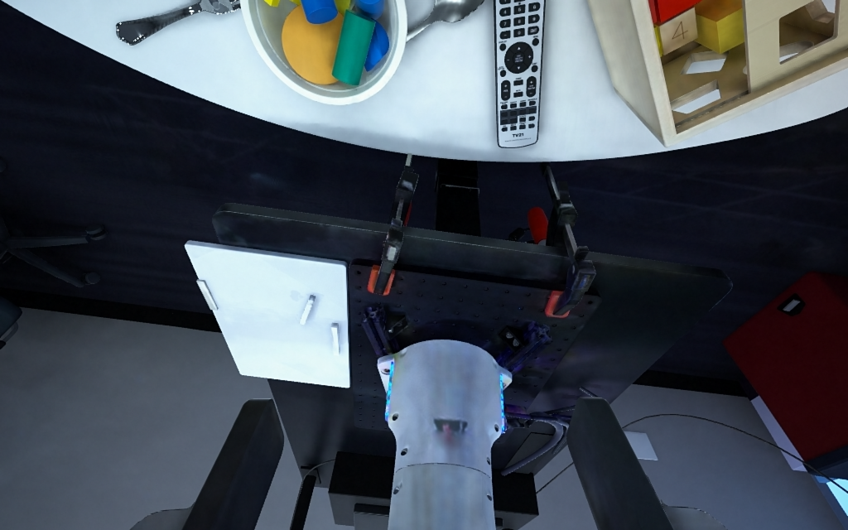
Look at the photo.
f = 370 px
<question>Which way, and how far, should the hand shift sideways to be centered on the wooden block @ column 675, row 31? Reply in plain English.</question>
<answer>For the wooden block @ column 675, row 31: 23.4 centimetres to the right.</answer>
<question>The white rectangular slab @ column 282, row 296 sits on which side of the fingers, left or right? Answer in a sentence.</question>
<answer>Pretty sure it's left.</answer>
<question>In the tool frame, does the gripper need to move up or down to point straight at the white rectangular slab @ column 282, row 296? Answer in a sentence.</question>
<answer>In the end effector's frame, pointing straight at the white rectangular slab @ column 282, row 296 requires the gripper to move down.</answer>
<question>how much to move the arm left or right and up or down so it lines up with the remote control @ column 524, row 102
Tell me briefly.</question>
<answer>Just 11.3 centimetres to the right and 4.1 centimetres up.</answer>
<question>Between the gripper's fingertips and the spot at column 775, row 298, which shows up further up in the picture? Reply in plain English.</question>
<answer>The spot at column 775, row 298 is further up in the picture.</answer>
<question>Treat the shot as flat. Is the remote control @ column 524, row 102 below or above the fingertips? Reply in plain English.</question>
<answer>In the shot, the remote control @ column 524, row 102 is above the fingertips.</answer>
